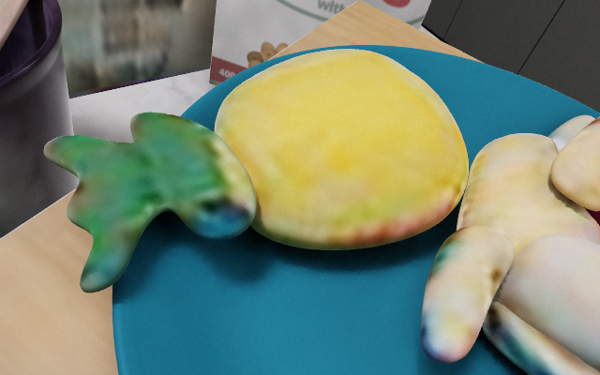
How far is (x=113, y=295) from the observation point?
131mm

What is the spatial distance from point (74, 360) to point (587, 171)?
171 mm

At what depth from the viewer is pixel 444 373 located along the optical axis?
0.518 feet

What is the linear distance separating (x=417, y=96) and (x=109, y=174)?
112mm

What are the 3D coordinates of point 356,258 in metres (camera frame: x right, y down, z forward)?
(0.021, 0.026, 0.181)

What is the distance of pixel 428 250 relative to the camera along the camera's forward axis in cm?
19.1

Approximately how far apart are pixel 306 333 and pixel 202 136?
7.1 centimetres

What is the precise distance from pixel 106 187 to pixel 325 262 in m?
0.079

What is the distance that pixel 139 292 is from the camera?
13.5 cm

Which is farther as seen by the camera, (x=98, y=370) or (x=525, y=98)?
(x=525, y=98)

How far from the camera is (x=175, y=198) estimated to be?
0.461 ft

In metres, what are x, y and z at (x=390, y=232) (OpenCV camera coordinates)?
(0.030, 0.015, 0.162)

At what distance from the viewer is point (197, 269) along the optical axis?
156 mm

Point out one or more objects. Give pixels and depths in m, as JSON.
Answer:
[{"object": "yellow plush pineapple", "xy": [376, 185], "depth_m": 0.156}]

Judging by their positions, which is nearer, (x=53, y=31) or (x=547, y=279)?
(x=547, y=279)

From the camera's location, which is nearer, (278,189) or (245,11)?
(278,189)

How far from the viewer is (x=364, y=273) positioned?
177mm

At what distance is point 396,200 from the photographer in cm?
15.8
